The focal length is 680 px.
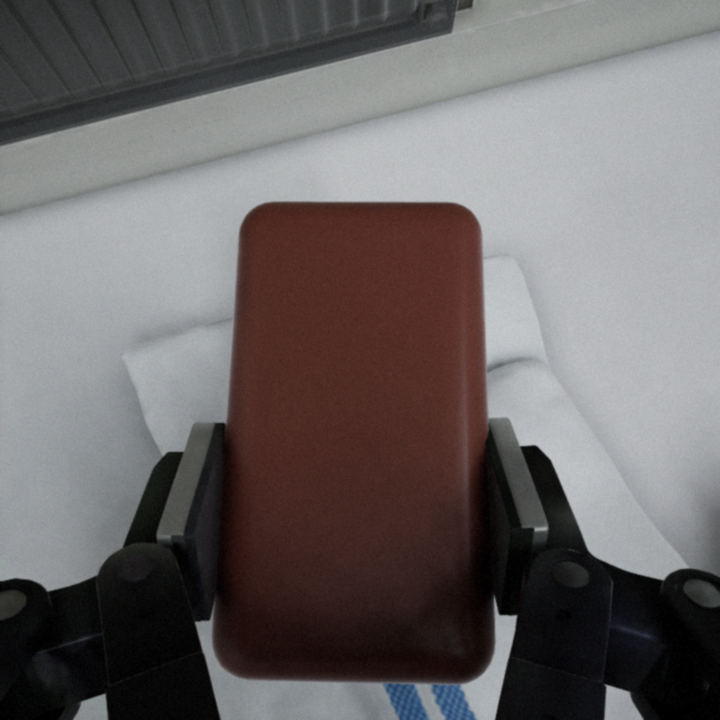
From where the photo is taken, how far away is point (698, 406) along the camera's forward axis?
28.1 cm

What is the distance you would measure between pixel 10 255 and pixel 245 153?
112 mm

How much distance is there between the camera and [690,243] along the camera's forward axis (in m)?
0.296

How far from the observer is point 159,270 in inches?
11.68

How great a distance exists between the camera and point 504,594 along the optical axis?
122mm

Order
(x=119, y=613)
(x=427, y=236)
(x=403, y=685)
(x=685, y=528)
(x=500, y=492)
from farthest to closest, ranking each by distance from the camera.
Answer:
(x=685, y=528)
(x=403, y=685)
(x=427, y=236)
(x=500, y=492)
(x=119, y=613)

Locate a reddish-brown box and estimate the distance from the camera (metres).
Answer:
(402,436), 0.134 metres

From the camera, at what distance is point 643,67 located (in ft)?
1.033

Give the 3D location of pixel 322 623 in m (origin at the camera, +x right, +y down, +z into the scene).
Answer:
(-0.007, 0.049, 0.125)

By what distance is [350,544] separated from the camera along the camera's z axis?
12.9cm

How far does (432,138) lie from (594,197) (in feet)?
0.252

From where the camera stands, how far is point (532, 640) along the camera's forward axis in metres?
0.096

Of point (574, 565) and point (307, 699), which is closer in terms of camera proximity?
point (574, 565)

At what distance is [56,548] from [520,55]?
0.282m

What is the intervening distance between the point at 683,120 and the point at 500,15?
10.4cm

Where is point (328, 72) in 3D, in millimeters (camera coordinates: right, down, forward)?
(-12, -114, 269)

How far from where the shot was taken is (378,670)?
4.90 inches

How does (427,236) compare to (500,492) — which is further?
(427,236)
